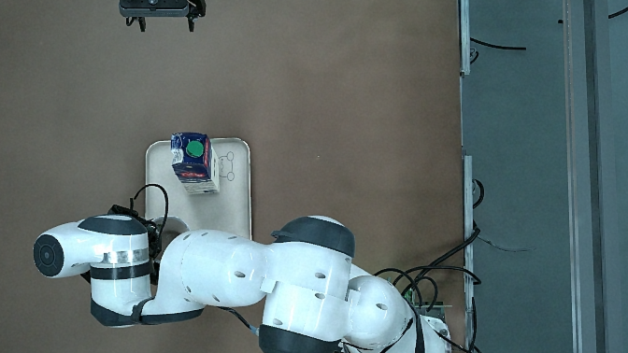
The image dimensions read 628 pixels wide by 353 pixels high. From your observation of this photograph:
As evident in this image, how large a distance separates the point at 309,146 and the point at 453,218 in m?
0.341

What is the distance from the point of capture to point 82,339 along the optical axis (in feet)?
7.334

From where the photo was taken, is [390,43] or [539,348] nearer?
[390,43]

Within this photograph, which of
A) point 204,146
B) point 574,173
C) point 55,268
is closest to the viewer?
point 574,173

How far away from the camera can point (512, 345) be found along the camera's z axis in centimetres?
295.9

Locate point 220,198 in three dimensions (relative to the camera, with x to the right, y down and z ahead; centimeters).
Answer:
(-19.8, 4.6, 232.1)

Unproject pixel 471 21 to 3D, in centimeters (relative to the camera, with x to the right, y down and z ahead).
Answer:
(46.6, -45.7, 326.3)

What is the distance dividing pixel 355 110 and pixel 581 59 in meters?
1.252

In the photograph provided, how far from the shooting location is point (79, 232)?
1782 millimetres

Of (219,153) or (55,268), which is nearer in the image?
(55,268)

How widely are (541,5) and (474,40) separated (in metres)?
0.237

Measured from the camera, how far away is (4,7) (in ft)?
8.121

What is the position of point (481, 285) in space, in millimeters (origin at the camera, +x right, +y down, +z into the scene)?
(459, 298, 3013)

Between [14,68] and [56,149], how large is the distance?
8.61 inches

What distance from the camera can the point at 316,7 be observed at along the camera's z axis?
8.071 ft

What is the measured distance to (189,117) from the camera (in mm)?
2384

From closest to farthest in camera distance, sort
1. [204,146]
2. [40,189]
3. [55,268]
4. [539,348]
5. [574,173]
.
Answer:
[574,173], [55,268], [204,146], [40,189], [539,348]

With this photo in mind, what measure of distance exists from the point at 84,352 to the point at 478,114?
4.704 ft

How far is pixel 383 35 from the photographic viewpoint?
2435 mm

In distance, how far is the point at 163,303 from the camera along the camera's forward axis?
1.656 m

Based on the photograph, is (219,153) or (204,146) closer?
(204,146)

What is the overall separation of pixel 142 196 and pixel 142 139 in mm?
128

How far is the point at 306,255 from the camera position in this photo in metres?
1.535
